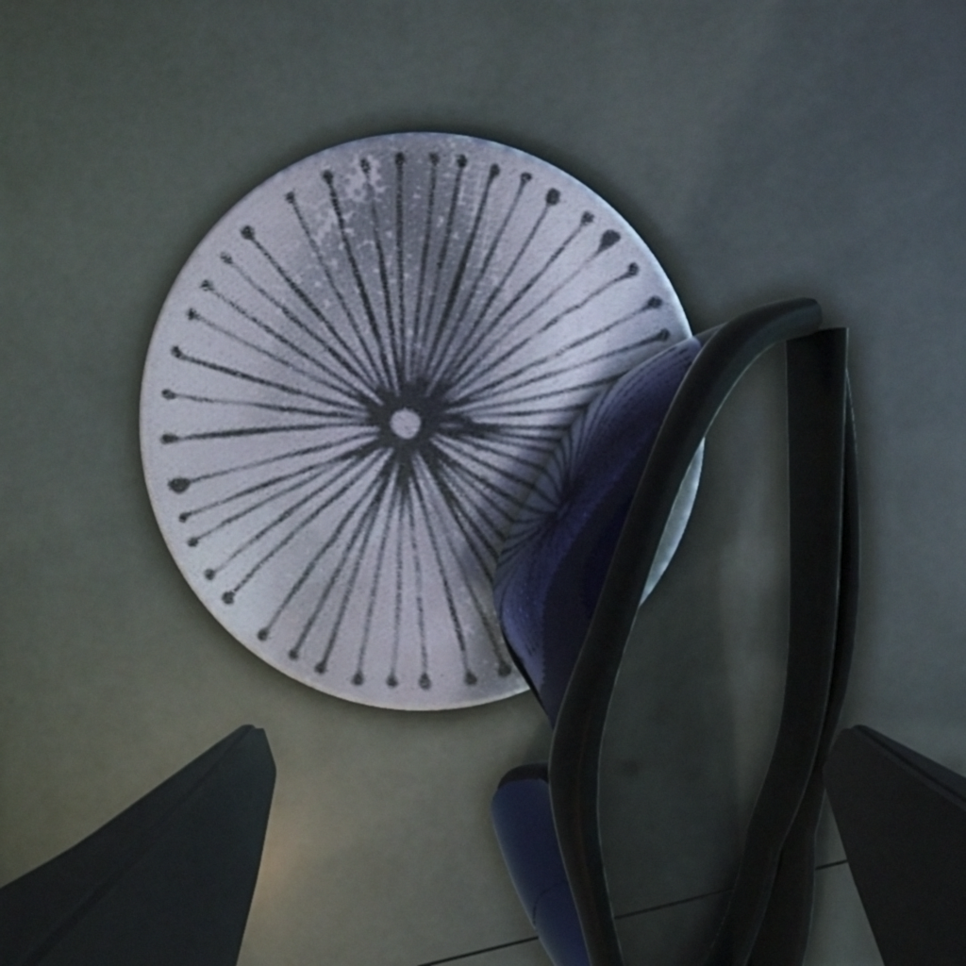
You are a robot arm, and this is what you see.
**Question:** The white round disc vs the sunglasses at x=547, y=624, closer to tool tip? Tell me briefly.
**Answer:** It would be the sunglasses.

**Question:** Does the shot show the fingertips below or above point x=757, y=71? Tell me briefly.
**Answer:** The fingertips appear below point x=757, y=71 in the shot.

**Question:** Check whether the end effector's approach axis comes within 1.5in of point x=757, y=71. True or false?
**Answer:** false

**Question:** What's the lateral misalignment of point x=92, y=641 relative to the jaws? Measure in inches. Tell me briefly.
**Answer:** Probably 3.4in left.

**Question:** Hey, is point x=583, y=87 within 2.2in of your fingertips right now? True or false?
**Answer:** false

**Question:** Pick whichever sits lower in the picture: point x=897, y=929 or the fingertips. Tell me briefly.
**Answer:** Point x=897, y=929 is lower in the picture.

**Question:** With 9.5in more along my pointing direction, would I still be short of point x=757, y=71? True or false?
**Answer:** false

